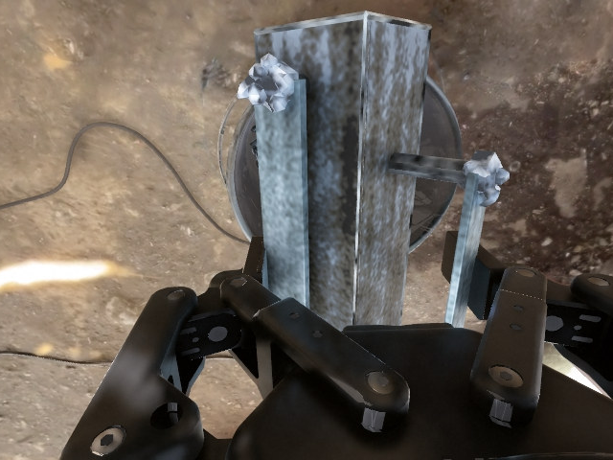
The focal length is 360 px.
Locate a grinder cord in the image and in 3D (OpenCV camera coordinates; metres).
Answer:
[98, 125], at (-0.381, -0.192, 0.642)

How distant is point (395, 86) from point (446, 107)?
1.203ft

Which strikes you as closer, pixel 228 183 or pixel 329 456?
pixel 329 456

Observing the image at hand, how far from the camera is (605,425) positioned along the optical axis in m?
0.07

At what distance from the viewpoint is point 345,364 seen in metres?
0.07

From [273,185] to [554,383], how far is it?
0.310 feet

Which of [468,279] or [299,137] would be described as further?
[468,279]

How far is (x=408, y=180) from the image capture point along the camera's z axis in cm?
15.0

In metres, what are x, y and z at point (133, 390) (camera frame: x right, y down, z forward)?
(-0.036, 0.033, 0.073)

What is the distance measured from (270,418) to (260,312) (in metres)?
0.03

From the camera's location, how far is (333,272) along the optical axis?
140 millimetres

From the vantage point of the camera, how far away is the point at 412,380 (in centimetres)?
7.9

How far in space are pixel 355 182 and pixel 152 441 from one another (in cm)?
9.0

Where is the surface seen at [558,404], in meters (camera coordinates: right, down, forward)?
(0.050, 0.035, 0.073)

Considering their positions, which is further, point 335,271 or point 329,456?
point 335,271

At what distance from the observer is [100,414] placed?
0.221 feet

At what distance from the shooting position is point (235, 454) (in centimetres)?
6.4

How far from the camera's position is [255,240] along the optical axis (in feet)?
0.49
